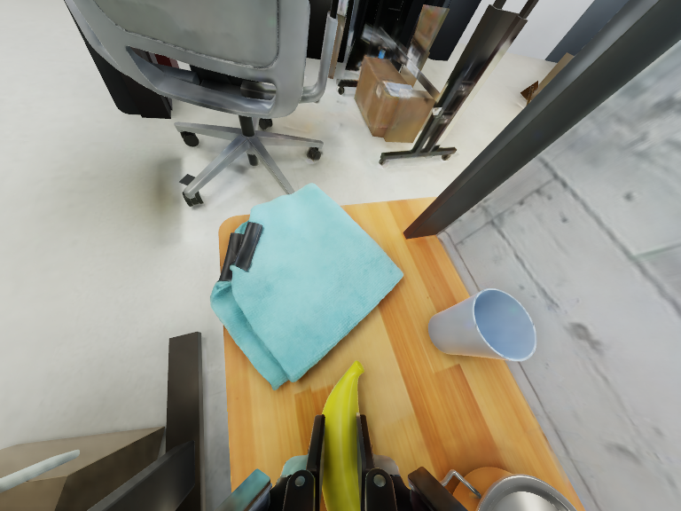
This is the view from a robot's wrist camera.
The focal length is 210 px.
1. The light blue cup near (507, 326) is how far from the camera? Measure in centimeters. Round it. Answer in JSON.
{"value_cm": 16}
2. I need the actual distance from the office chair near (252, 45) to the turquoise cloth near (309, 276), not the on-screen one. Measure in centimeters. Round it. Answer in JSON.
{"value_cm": 55}
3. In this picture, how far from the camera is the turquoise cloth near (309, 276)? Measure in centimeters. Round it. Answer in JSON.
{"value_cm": 19}
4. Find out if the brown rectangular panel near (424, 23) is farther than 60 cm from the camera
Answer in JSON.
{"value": true}
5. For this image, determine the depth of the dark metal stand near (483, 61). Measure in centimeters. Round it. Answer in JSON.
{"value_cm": 85}
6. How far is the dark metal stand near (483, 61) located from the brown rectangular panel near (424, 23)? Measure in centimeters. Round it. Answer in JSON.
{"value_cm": 77}
